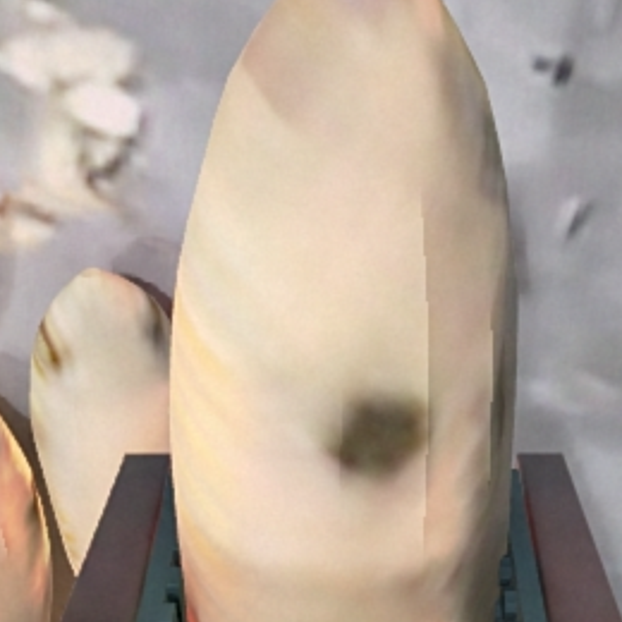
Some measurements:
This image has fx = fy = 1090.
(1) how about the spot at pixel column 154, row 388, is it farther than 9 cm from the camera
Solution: yes
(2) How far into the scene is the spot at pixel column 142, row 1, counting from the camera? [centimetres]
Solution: 15.1
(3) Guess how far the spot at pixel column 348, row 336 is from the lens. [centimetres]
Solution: 7.9
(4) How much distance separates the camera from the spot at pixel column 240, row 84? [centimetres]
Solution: 7.7
